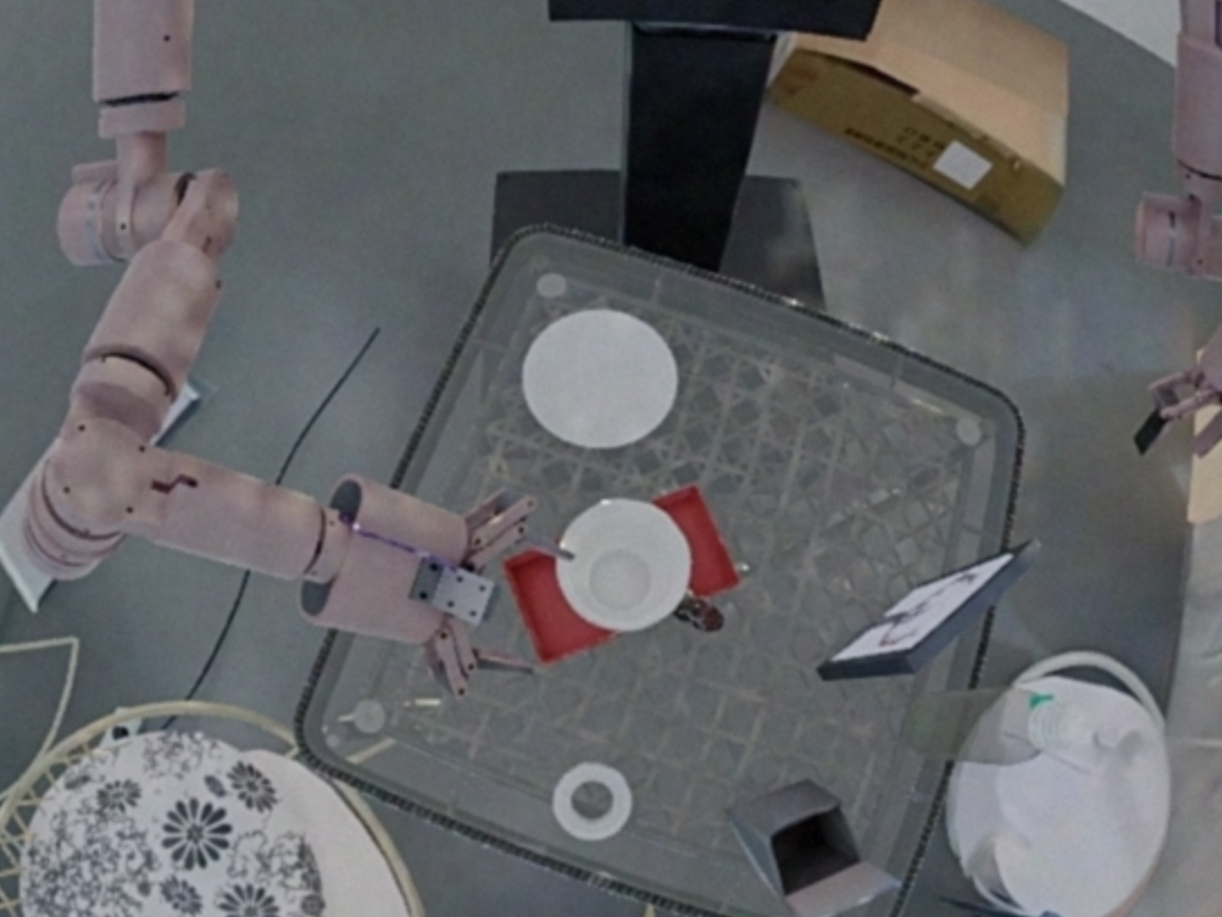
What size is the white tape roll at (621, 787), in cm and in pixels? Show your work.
Real size ~ 6.7 cm
Edges: (558, 784), (626, 818)
Size in the image = sqrt((626 - 558)**2 + (818 - 784)**2) = 76 px
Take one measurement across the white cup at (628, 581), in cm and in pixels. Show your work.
Real size ~ 10.2 cm
Edges: (577, 608), (689, 551)
Size in the image = sqrt((689 - 577)**2 + (608 - 551)**2) = 126 px
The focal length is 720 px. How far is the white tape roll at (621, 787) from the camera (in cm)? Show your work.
Distance = focal length * real size / size in the image = 720 * 6.7 / 76 = 63.5 cm
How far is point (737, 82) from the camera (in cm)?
58.5
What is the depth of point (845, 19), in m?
0.47
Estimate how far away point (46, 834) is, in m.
0.69
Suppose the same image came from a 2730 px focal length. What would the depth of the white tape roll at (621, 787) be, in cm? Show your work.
Distance = focal length * real size / size in the image = 2730 * 6.7 / 76 = 240.7 cm
